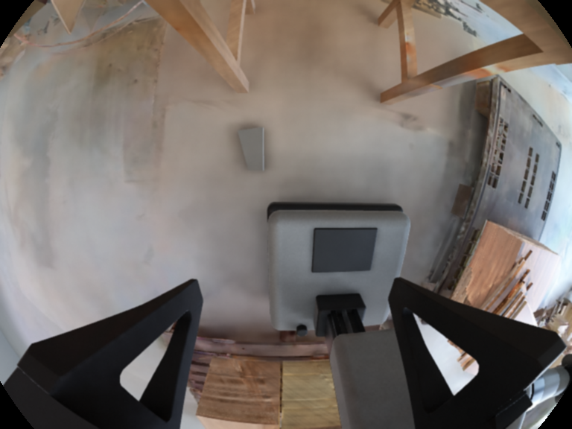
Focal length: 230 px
### Which is at less depth: the wooden board at (516, 275) or the gray pallet at (507, 188)?
the wooden board

### Give me the depth of the spot at pixel (433, 4).
560 mm

### Is the camera closer to the spot at pixel (255, 19) than to the spot at pixel (37, 179)? Write 1 for yes and 0 for no.
1

### So how far away from us is the gray tapered block at (255, 141) in this picture?
735 mm

### If you measured straight from the wooden board at (516, 275) to the gray tapered block at (255, 141) with a ruler, what would you get?
1039 mm

### If I'm looking through this camera, how far away is the spot at pixel (96, 127)?
725 mm

### Can you tell how far the spot at pixel (129, 176) is from the camera?
797 mm

### Compute the depth of the spot at pixel (388, 3) in camera coordinates.
584 mm

